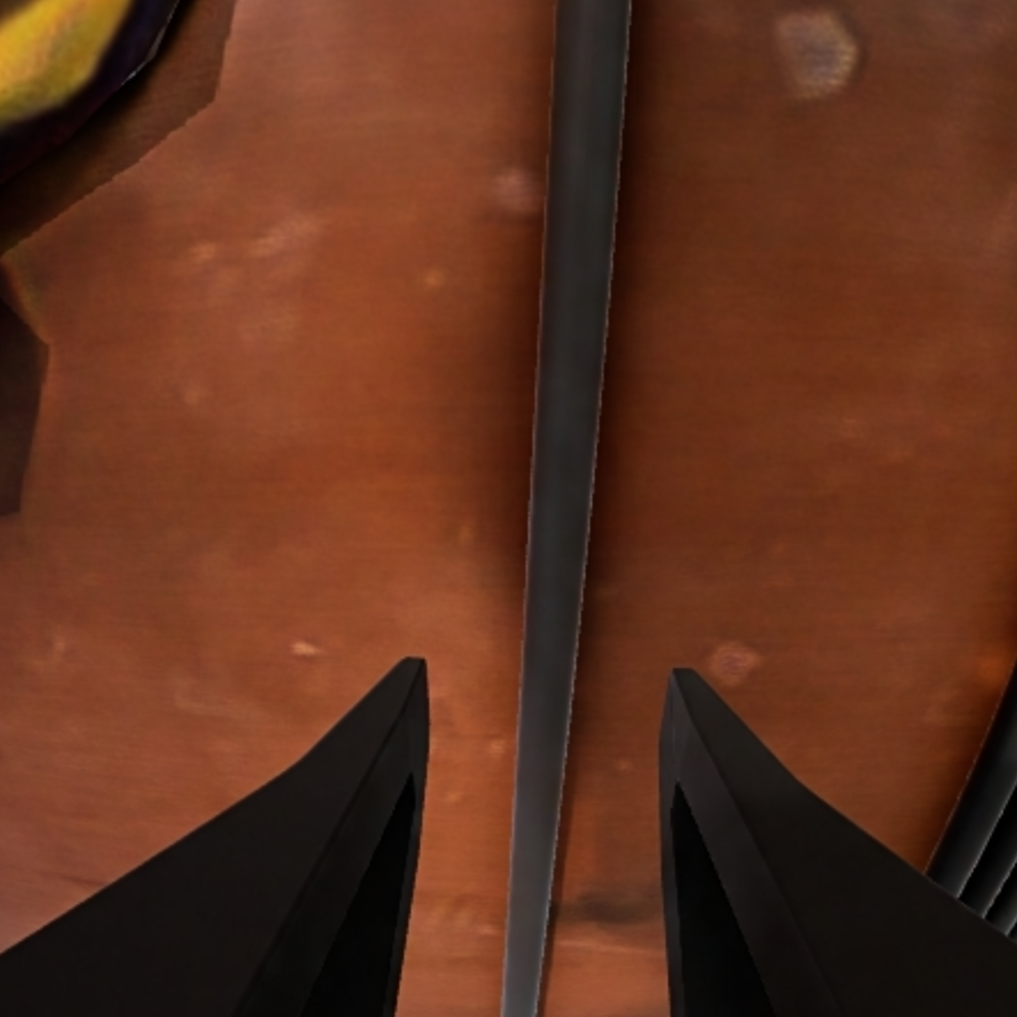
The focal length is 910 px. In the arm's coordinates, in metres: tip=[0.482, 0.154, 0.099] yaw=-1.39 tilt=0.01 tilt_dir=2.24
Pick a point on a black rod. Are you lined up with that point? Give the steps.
Black rod: at (588, 14)
Where the gripper would land: (553, 544)
Error right in the picture ≈ 0.001 m
Error up in the picture ≈ 0.080 m
Picture right, in the arm's axes = (cos(yaw), sin(yaw)) = (cos(-1.39), sin(-1.39)) = (0.180, -0.984)
Picture up, in the arm's axes = (-sin(yaw), cos(yaw)) = (0.984, 0.180)
Move = error right × picture right + error up × picture up = 0.001 × (0.180, -0.984) + 0.080 × (0.984, 0.180) = (0.079, 0.013) m
Goal = tip + move = (0.482, 0.154) + (0.079, 0.013) = (0.561, 0.167) m
Length of the move = √(0.079² + 0.013²) = 0.080 m
Lined up (within 0.02 m)? 0.080 ≥ 0.02, so no
